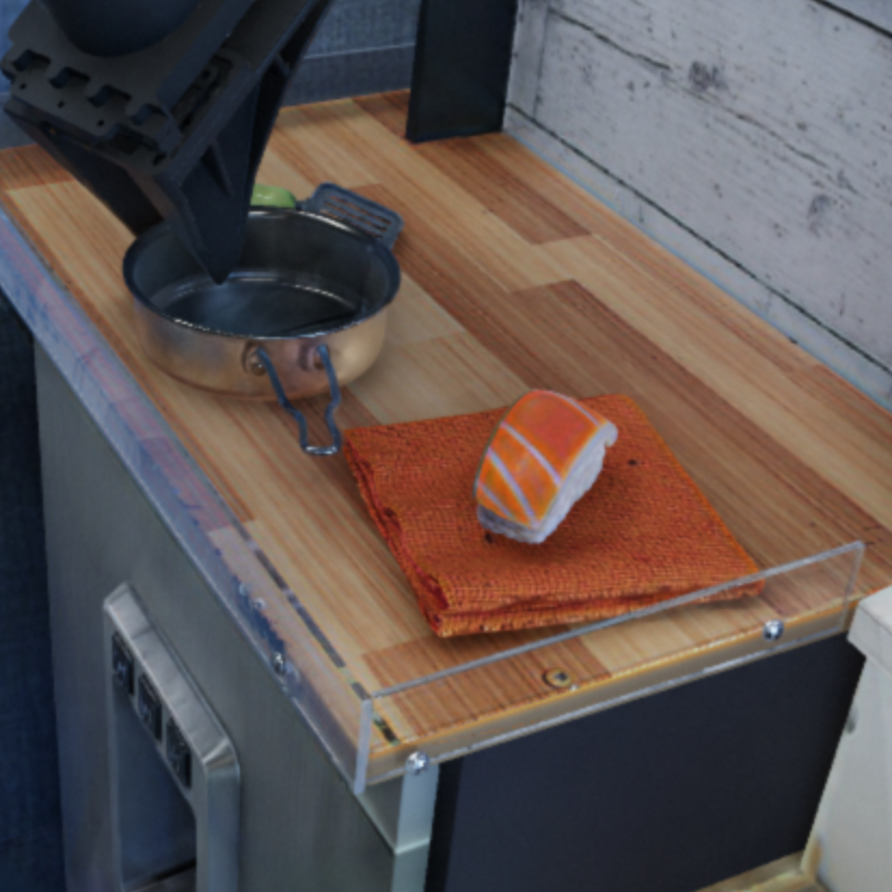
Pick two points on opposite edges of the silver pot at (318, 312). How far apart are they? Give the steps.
True size ~ 9.7 cm
Opposite edges: (125, 256), (375, 358)
Apparent size = sqrt((375 - 125)**2 + (358 - 256)**2) = 270 px
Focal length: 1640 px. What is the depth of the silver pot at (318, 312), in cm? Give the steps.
Distance = focal length * true size / apparent size = 1640 * 9.7 / 270 = 58.9 cm
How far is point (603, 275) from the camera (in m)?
0.654
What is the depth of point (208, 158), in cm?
55.9
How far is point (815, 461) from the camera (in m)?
0.552
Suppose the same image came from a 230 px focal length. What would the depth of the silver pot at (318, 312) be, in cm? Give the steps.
Distance = focal length * true size / apparent size = 230 * 9.7 / 270 = 8.3 cm
